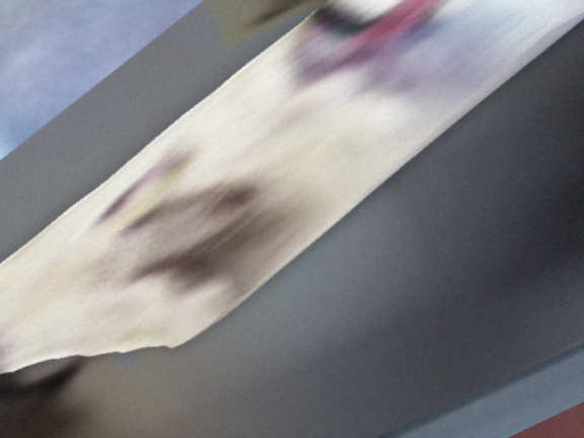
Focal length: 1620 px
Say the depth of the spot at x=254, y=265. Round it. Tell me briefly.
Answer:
That's 90 cm.
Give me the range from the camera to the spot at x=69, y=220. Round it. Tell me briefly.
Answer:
Its depth is about 92 cm.
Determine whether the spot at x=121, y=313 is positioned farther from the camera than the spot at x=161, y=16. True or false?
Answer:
False
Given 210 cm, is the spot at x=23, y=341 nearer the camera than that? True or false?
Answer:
True
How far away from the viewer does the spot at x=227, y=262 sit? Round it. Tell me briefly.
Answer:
Approximately 90 cm.
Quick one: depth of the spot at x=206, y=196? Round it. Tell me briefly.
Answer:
Somewhere near 92 cm.
